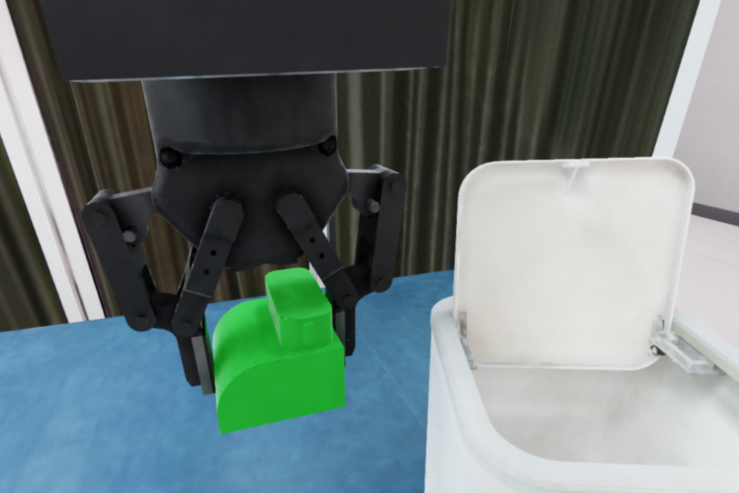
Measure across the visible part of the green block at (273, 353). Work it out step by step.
True size ≈ 7.0 cm
Opposite edges: (262, 298), (288, 419)
Apparent size = √((288 − 262)² + (419 − 298)²) = 124 px
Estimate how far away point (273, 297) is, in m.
0.205
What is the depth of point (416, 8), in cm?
9.9
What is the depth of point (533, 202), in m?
0.223
